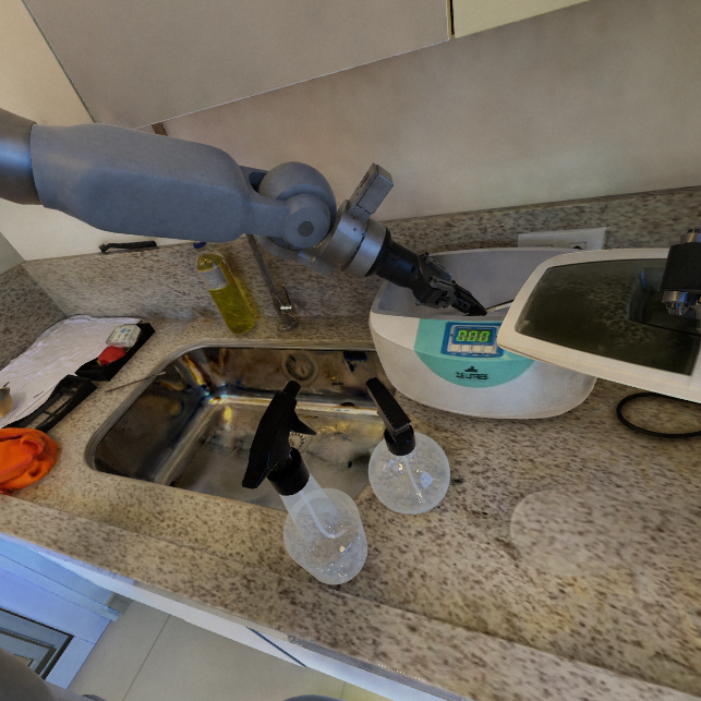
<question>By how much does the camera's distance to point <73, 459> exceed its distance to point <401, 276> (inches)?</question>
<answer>7.3</answer>
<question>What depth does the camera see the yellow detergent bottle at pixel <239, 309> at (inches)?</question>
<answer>32.5</answer>
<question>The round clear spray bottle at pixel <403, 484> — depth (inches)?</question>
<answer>16.2</answer>
